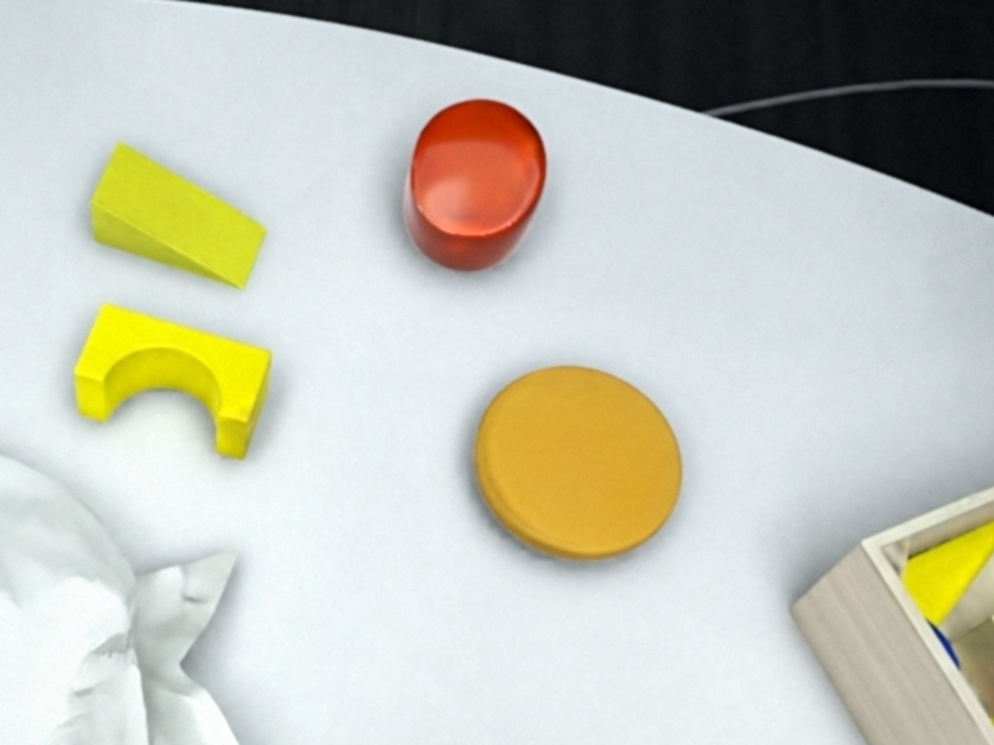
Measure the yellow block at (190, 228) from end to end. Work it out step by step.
True size ≈ 6.4 cm
Endpoints: (97, 186), (255, 258)
Size in the image = √((255 − 97)² + (258 − 186)²) = 174 px
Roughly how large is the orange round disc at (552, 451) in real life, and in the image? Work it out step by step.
True size ≈ 7.2 cm
Endpoints: (482, 416), (672, 511)
Size in the image = √((672 − 482)² + (511 − 416)²) = 212 px
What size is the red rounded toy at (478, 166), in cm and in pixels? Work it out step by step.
True size ≈ 6.3 cm
Endpoints: (457, 270), (492, 100)
Size in the image = √((492 − 457)² + (270 − 100)²) = 174 px
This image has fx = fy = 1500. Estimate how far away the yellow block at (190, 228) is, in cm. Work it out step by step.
Depth = focal length × true size / size in the image = 1500 × 6.4 / 174 = 55.2 cm
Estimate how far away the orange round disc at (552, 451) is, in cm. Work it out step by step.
Depth = focal length × true size / size in the image = 1500 × 7.2 / 212 = 50.9 cm
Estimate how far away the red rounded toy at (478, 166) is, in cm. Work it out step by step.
Depth = focal length × true size / size in the image = 1500 × 6.3 / 174 = 54.3 cm
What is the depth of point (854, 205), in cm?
60.6
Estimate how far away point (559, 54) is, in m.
1.543
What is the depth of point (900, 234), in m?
0.602
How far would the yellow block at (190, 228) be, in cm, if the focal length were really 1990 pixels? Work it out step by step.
Depth = focal length × true size / size in the image = 1990 × 6.4 / 174 = 73.2 cm
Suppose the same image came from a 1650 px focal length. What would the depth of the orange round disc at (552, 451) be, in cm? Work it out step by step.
Depth = focal length × true size / size in the image = 1650 × 7.2 / 212 = 56.0 cm
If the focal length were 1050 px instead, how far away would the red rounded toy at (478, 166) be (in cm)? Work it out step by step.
Depth = focal length × true size / size in the image = 1050 × 6.3 / 174 = 38.0 cm
